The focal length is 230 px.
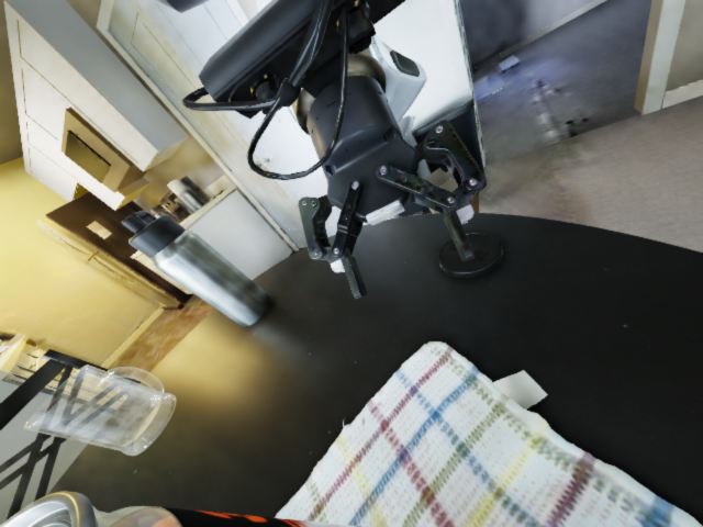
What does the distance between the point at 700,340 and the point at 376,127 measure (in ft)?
0.904

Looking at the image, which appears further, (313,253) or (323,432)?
(323,432)

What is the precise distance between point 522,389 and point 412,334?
113 millimetres

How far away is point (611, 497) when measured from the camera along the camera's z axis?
13.2 cm

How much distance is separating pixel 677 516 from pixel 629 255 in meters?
0.197

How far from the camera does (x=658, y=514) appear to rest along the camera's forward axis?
0.399 feet

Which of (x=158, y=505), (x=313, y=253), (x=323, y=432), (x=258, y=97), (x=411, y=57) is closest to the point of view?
(x=258, y=97)

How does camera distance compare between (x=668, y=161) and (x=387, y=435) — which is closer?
(x=387, y=435)

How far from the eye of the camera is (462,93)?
56.55 inches

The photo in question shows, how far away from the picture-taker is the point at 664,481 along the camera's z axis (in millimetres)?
130

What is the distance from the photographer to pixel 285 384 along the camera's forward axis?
324mm

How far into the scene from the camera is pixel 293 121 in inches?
60.21

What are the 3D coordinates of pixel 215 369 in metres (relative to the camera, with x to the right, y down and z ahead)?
(-0.265, 0.207, 0.440)

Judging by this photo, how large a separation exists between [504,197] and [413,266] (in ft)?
4.919

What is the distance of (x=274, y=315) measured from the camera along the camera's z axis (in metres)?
0.467

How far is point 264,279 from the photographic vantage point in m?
0.621

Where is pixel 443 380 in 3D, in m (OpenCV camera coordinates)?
(0.089, 0.114, 0.220)
